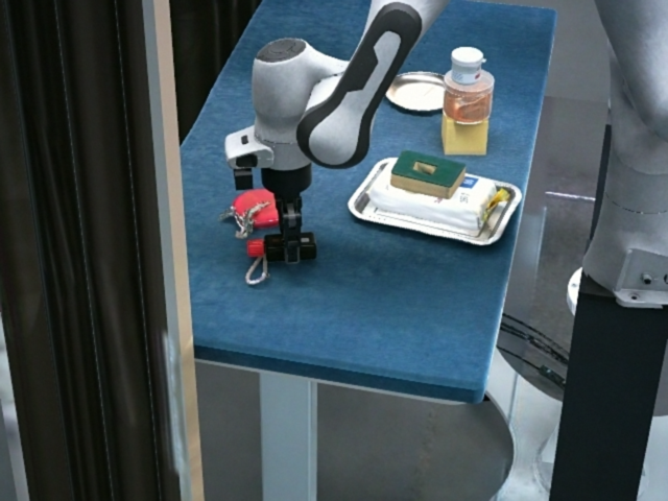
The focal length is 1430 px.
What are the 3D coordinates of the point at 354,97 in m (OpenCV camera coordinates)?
(0.027, -0.201, 1.873)

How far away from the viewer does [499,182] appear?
2.328m

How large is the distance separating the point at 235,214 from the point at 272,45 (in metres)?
0.346

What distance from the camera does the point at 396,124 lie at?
250.3 cm

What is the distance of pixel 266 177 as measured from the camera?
2071mm

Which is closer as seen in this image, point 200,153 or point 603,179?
point 200,153

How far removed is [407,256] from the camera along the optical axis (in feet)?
7.174

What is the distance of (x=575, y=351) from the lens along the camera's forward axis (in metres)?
2.186

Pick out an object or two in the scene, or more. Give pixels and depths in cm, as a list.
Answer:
- red disc (257, 212): 225.2 cm
- yellow cube (466, 142): 241.0 cm
- clear plastic tub (475, 112): 236.5 cm

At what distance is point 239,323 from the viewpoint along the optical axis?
2050mm

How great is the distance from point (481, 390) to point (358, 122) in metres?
0.406

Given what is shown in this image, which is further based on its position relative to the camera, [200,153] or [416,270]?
[200,153]

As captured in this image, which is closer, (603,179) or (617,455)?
(617,455)

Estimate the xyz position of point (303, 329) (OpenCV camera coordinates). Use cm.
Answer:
(-4.4, 11.3, 204.0)

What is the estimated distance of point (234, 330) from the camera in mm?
2037

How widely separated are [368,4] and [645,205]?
102.9cm

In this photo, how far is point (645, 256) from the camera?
206.2cm

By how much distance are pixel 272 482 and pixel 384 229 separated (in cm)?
43.7
